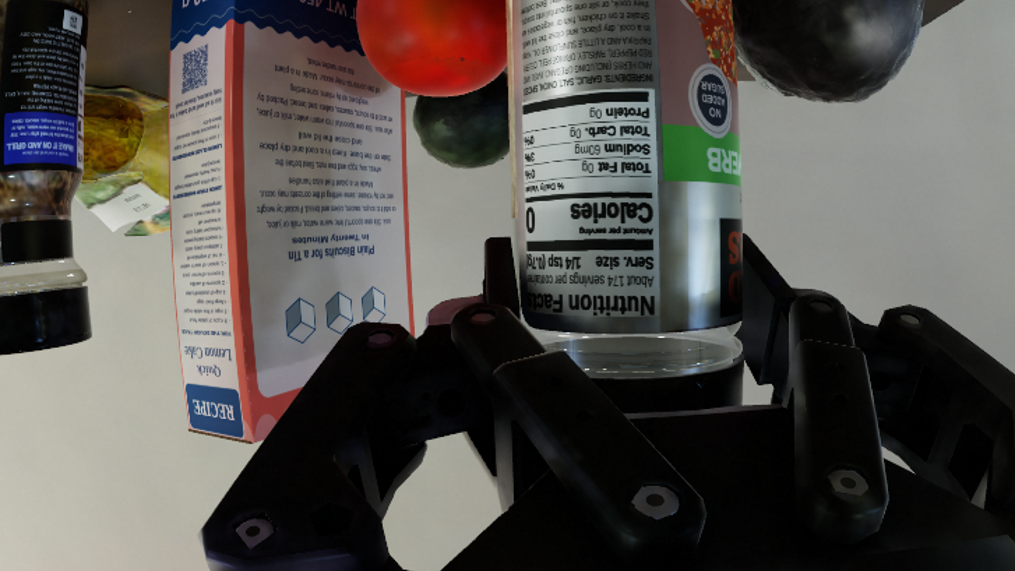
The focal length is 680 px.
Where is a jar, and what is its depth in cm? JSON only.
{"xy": [613, 208], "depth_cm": 12.9}
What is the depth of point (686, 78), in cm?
12.6
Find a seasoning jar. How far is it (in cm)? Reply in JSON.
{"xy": [36, 176], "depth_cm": 18.1}
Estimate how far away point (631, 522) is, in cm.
7.3
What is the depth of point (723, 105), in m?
0.13
